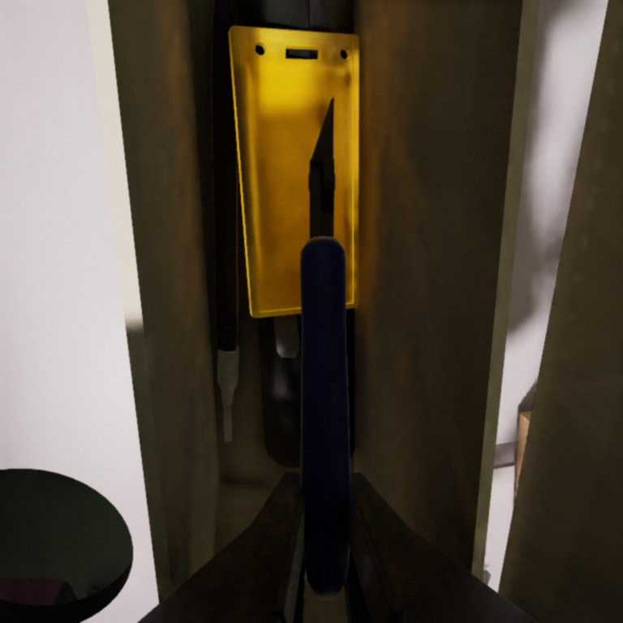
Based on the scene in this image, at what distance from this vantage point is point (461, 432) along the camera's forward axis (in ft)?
0.28

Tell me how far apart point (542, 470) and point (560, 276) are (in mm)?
32

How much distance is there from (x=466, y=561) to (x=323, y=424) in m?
0.04

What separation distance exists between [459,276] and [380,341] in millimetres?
57

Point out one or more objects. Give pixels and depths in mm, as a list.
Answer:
- blue nippers (316,380): 99 mm
- slim black rod (225,204): 145 mm

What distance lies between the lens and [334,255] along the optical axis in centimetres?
11.2

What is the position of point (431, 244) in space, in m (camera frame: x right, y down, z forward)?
(0.025, -0.014, 0.093)

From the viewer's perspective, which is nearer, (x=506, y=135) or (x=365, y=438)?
(x=506, y=135)

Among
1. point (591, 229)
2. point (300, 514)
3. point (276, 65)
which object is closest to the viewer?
point (591, 229)

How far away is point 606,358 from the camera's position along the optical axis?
6.0cm

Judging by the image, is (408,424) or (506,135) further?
(408,424)

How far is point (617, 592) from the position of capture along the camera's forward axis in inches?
2.46

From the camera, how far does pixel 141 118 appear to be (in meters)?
0.07

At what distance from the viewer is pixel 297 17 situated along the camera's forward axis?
0.13 meters

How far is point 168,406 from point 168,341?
0.038ft

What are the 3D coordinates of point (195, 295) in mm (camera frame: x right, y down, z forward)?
(-33, -4, 126)

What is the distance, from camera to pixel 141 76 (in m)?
0.07

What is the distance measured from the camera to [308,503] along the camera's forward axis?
93 millimetres
